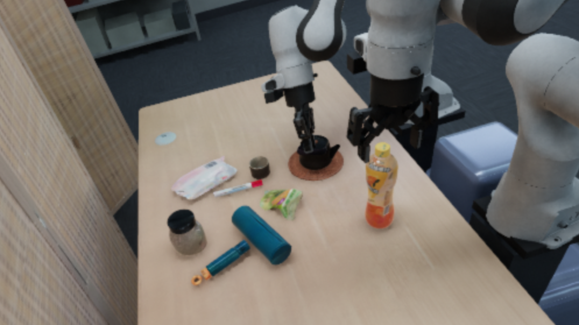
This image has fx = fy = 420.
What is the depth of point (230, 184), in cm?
122.1
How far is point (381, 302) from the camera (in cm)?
85.8
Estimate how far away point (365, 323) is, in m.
0.831
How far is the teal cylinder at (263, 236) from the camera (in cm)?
106.5
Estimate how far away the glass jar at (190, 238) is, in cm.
103.8
